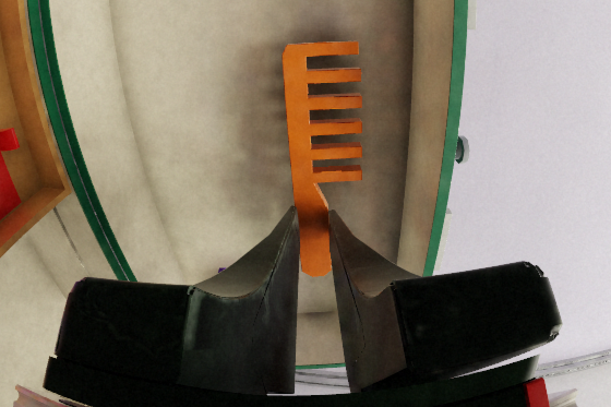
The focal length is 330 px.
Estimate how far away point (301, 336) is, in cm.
19.7
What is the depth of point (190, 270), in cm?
19.1
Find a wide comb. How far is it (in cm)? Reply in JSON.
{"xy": [308, 181], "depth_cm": 13.9}
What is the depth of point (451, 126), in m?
0.108
